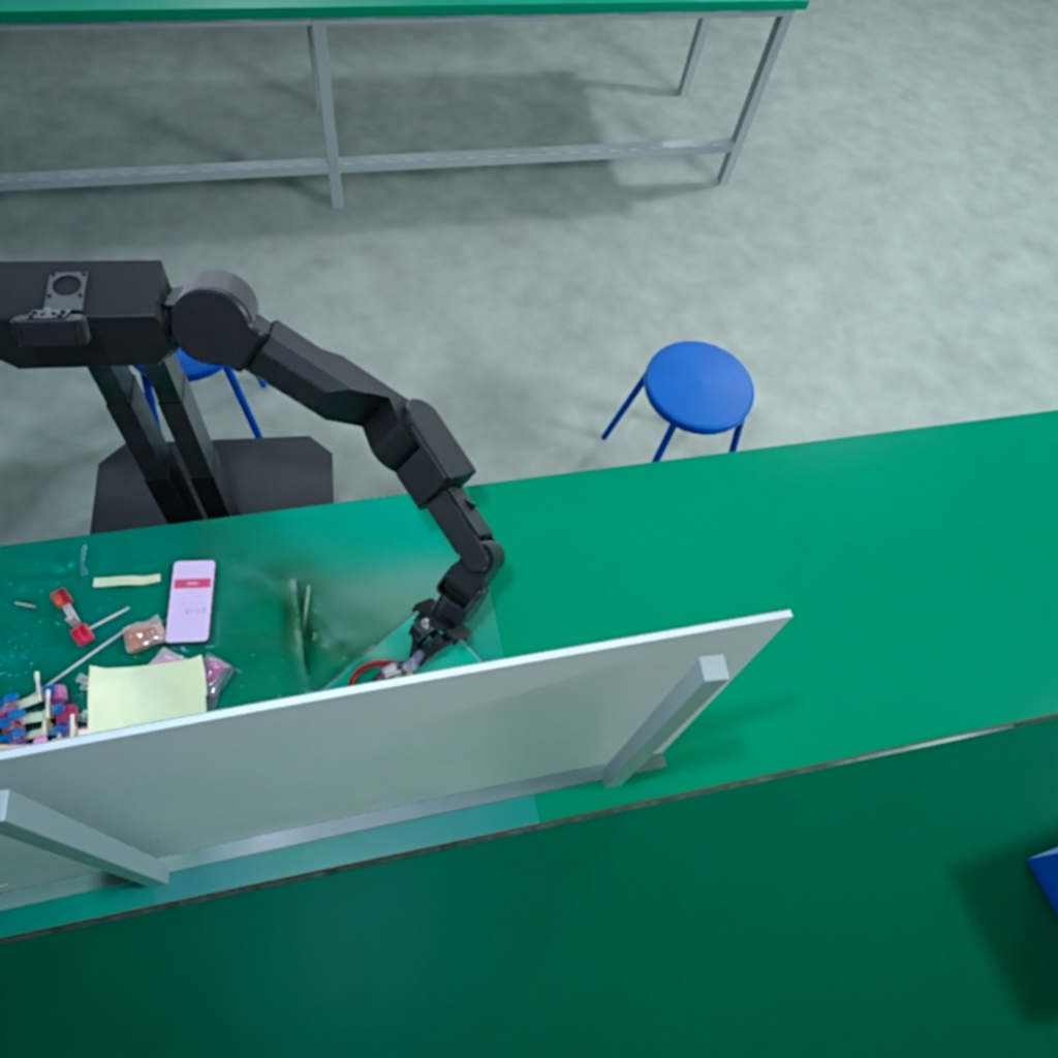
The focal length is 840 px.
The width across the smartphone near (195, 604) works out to 0.08m.
